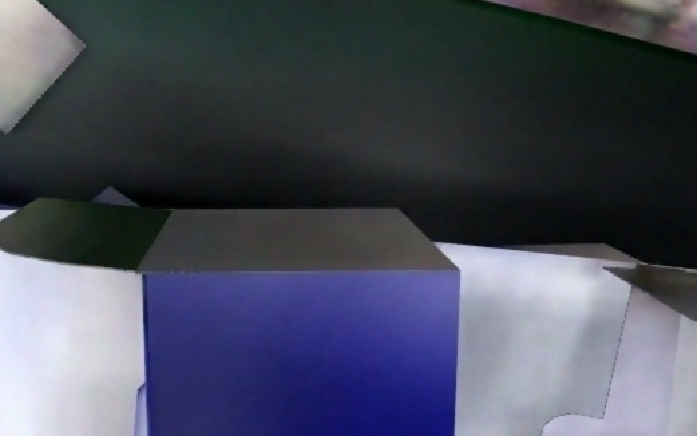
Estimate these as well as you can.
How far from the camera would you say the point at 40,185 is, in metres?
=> About 0.295 metres.
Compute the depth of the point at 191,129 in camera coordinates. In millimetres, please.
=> About 297 millimetres.
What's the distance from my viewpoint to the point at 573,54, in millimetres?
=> About 306 millimetres.
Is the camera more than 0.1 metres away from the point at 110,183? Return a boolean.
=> True
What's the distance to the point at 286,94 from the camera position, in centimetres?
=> About 29.9 centimetres.
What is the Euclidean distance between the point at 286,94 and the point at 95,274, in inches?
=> About 4.0 inches.
